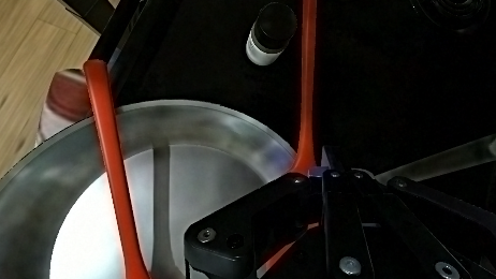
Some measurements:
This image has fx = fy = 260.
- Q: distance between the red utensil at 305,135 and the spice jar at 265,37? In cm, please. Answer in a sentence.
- The spice jar at 265,37 lies at a distance from the red utensil at 305,135 of about 10.7 centimeters.
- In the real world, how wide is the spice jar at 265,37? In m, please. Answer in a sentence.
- The spice jar at 265,37 has a width of 0.043 meters.
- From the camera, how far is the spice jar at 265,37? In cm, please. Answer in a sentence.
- In this image, the depth of the spice jar at 265,37 is roughly 24.3 centimeters.
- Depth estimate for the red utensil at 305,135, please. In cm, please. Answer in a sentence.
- In this image, the depth of the red utensil at 305,135 is roughly 26.8 centimeters.
